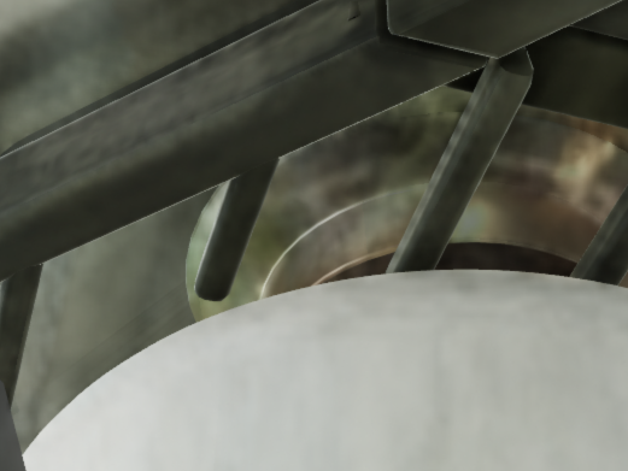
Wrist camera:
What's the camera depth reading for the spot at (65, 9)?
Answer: 0.269 m
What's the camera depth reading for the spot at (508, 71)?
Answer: 0.227 m
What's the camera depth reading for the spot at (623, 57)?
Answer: 0.242 m
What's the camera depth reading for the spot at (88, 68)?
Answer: 0.279 m
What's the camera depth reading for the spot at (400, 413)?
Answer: 0.214 m
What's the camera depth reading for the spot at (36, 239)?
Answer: 0.255 m
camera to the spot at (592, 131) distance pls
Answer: 0.308 m
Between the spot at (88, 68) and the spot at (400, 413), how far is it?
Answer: 0.106 m
